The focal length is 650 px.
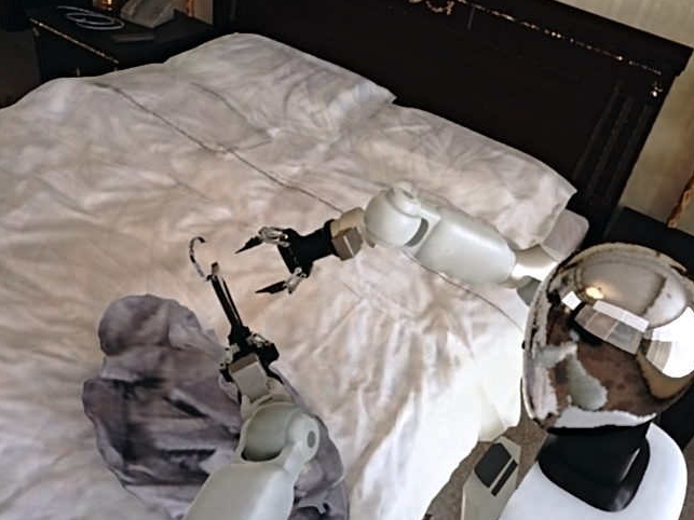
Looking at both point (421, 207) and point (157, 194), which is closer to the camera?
point (421, 207)

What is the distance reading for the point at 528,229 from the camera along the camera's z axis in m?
2.060

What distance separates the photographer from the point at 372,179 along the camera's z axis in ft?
7.048

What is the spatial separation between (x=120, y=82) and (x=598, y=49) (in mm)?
1661

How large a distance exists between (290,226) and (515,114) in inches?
40.59

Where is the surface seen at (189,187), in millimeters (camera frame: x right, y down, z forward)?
(-473, -221, 2011)

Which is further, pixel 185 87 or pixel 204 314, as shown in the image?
pixel 185 87

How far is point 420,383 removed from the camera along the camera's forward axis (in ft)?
4.952

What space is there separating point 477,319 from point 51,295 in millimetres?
1042

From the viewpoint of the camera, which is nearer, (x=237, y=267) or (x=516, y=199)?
(x=237, y=267)

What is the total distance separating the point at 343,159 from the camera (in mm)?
2222

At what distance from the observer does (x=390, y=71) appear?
8.558 feet

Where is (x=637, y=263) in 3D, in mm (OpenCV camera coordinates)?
(267, 3, 574)

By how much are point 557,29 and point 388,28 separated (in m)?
0.689

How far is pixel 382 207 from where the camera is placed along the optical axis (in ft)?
3.453

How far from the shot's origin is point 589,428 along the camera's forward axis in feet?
2.110

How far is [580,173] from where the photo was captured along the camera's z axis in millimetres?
2332
